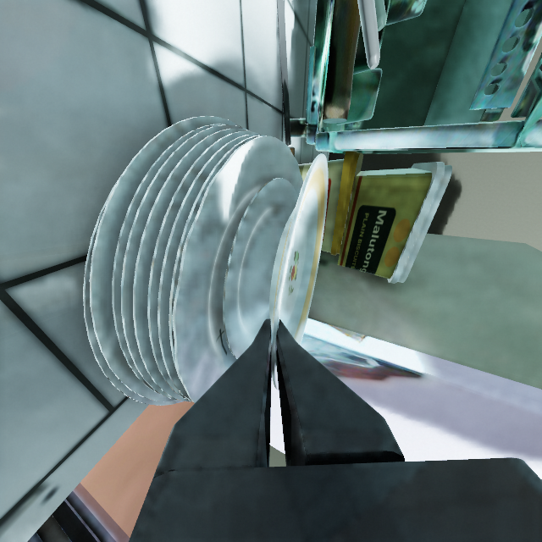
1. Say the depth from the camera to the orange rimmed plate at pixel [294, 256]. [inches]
6.9 inches.
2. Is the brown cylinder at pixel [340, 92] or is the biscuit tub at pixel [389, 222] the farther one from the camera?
The biscuit tub.
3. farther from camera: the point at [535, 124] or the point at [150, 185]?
The point at [535, 124].
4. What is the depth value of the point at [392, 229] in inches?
12.5 inches.
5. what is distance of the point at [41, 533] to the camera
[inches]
11.4 inches.
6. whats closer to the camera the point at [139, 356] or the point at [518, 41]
The point at [139, 356].
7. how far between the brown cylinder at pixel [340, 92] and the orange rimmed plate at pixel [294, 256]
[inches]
10.4 inches.
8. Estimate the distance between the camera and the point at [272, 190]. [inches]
5.9 inches.
